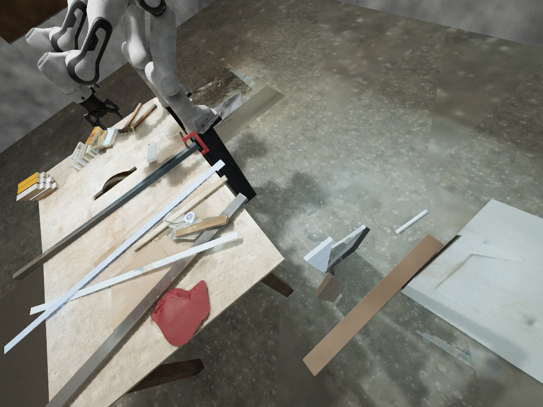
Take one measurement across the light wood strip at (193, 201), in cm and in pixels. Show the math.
Actual span ≈ 35.7 cm
Opposite edges: (169, 221), (226, 177)
Span in the image = √((226 - 169)² + (221 - 177)²) = 72 px
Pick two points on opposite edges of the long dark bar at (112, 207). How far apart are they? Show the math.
Actual span ≈ 119.5 cm
Opposite edges: (14, 279), (197, 145)
Span in the image = √((197 - 14)² + (279 - 145)²) = 227 px
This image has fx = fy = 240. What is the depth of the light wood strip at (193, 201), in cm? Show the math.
Depth = focal length · actual span / span in the image = 240 · 35.7 / 72 = 119.0 cm
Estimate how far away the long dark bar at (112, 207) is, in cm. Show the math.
Depth = focal length · actual span / span in the image = 240 · 119.5 / 227 = 126.3 cm
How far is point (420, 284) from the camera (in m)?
1.51
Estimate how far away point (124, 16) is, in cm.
128.4
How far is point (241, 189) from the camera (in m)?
2.03
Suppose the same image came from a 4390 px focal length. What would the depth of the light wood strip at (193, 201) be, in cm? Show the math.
Depth = focal length · actual span / span in the image = 4390 · 35.7 / 72 = 2176.7 cm
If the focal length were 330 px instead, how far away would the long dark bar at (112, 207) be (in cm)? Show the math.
Depth = focal length · actual span / span in the image = 330 · 119.5 / 227 = 173.7 cm
